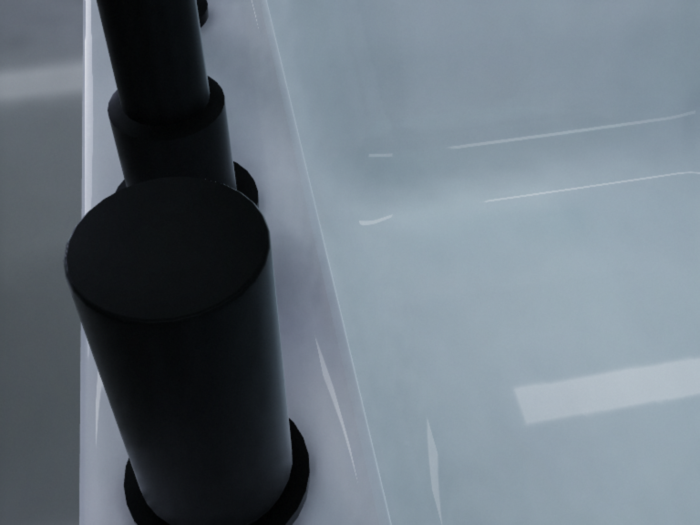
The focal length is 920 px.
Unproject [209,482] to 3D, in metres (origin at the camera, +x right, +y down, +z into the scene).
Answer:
(-0.030, 0.046, 0.193)

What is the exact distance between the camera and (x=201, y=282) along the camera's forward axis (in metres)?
0.160

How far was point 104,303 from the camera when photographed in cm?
15.7

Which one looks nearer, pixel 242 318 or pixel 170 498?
pixel 242 318

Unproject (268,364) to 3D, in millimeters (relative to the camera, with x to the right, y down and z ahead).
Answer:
(-16, 20, 180)

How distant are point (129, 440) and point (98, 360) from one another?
2.6 centimetres

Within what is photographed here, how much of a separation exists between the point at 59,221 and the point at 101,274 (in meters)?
0.990

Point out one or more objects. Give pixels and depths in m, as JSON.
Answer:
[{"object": "black tap knob", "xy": [164, 283], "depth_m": 0.160}]

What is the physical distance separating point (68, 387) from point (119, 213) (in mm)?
818

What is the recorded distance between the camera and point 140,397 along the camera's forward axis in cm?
17.2

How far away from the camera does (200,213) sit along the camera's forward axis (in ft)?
0.561

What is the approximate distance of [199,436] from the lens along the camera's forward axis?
0.180 meters

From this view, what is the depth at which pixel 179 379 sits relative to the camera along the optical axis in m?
0.166

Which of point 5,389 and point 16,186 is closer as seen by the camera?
point 5,389

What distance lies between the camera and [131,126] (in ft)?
0.830

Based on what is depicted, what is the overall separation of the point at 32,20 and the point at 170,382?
53.49 inches

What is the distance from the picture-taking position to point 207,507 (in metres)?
0.201

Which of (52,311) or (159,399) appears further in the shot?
(52,311)
